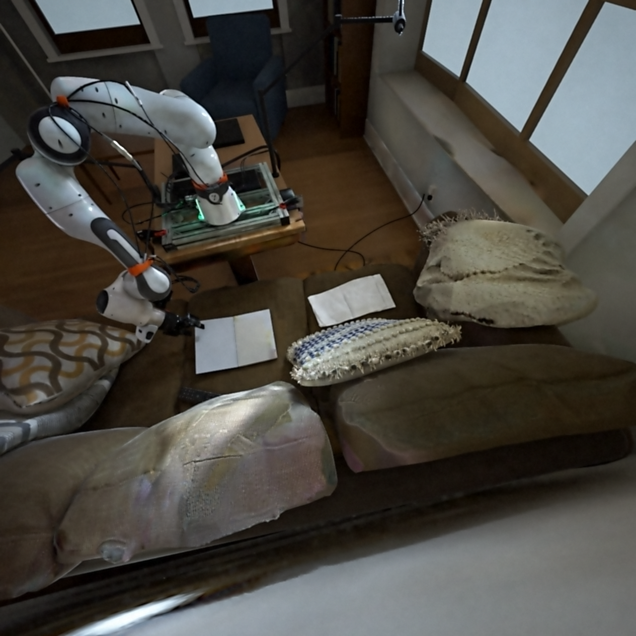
What's the camera's distance to the booklet seen at (245, 336) (centimetres)? No need to be exact. Number only.
112
Give me the depth of the white towel seen at (353, 292). In centimetres, please. No need to be exact. Number only.
120
How far is the cream fringed fabric seen at (472, 271) from me, looking through this camera (centimetres)? No need to be exact. Number only.
96
Taking the spot at pixel (410, 458) as the closer one, how much farther is the spot at pixel (9, 389) (centimetres)? No need to be exact. Number only.
21
How far does the spot at pixel (406, 249) lie from the point of view of this shot (centimetres)? No need to be exact. Number only.
204
Find the distance between the cushion seen at (404, 413) and the camera. In centimetres, please. No need to be exact. Number only.
56
How far from the camera would you say the spot at pixel (176, 358) is (centimetres)? No need to be exact. Number only.
110
Which one is closer up, the spot at pixel (575, 623) or the spot at pixel (170, 632)?
spot at pixel (575, 623)
